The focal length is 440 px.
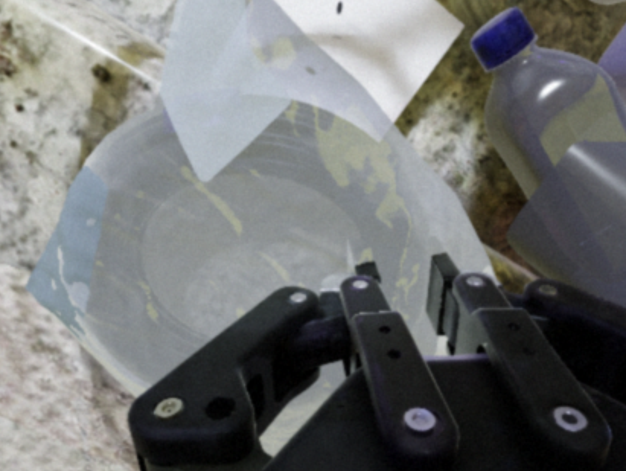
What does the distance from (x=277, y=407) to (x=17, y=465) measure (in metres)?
0.232

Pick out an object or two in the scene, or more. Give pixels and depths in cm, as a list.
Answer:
- clear bottle (535,83): 24.0 cm

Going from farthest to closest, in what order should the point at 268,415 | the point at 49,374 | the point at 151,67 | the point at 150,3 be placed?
the point at 150,3 → the point at 49,374 → the point at 151,67 → the point at 268,415

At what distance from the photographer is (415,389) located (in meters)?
0.078

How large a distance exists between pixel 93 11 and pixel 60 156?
61 mm

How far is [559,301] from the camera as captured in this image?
113 mm

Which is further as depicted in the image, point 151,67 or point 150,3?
point 150,3

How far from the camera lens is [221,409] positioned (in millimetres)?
85

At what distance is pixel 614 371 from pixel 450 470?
0.062m

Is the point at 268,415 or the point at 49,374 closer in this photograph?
the point at 268,415

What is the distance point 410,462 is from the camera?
0.220ft

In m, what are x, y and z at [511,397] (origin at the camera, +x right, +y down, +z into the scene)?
(0.038, 0.031, 0.081)

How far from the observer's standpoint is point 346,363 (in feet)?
0.416

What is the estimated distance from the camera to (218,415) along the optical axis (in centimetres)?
8.2

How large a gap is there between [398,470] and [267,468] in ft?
0.072

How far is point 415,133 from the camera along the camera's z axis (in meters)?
0.301

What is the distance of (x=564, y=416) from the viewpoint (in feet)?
0.235

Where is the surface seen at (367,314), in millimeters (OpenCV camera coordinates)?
(13, 19, 102)
